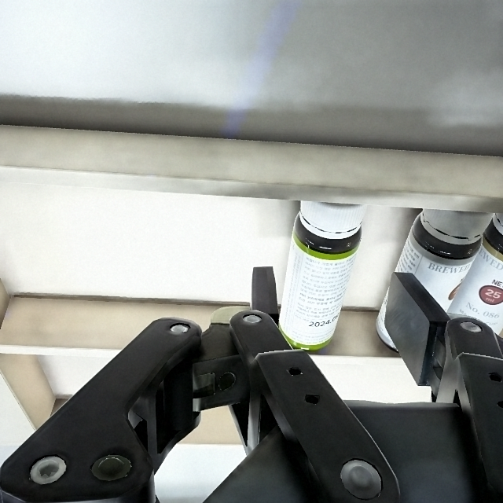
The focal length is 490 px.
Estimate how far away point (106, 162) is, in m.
0.143
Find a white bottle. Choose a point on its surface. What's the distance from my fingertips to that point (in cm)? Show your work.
Where the fingertips would meet: at (328, 293), depth ≈ 17.4 cm
White bottle: at (327, 273), depth ≈ 16.8 cm
Forward = object depth - fingertip depth = 16.8 - 17.4 = -0.6 cm
Right of the fingertips ≈ -0.1 cm
Down from the fingertips ≈ -0.7 cm
Straight-line distance = √(forward² + right² + down²) = √((-0.6)² + (-0.1)² + (-0.7)²) = 0.9 cm
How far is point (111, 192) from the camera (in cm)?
17.5
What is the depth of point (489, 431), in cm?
8.3
